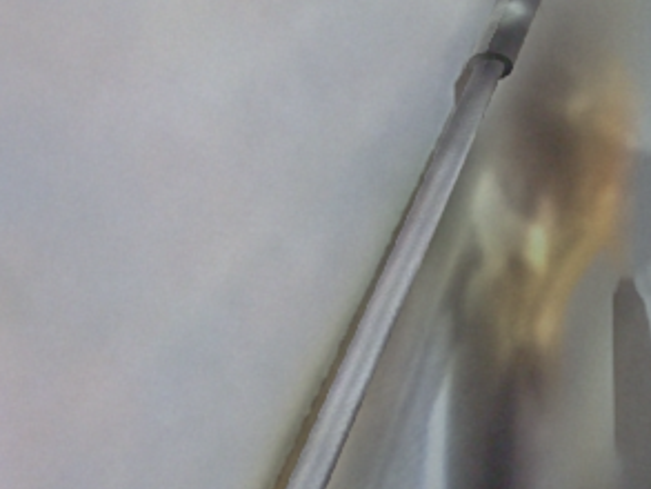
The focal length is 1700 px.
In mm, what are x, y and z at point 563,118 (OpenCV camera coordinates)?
(82, -43, 582)

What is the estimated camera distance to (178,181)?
1.240 ft

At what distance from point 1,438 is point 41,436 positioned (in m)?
0.013

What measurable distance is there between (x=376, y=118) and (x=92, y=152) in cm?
12.8

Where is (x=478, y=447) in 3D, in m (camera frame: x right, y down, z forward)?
(0.050, 0.066, 0.552)

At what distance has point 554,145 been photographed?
578 mm

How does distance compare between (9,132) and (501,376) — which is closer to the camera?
(9,132)

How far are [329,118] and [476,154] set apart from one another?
97 mm

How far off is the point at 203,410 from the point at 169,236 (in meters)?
0.046

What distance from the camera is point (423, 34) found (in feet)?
1.567

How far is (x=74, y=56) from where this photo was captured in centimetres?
33.9

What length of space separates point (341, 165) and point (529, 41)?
12.8cm

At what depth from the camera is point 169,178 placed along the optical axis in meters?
0.375

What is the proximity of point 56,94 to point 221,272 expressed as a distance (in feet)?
0.256

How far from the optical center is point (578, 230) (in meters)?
0.609

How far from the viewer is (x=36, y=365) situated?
0.341m

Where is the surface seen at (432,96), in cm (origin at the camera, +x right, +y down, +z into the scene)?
(3.1, -4.3, 48.8)

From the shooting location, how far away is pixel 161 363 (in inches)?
15.00

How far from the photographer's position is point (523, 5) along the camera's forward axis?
505 mm
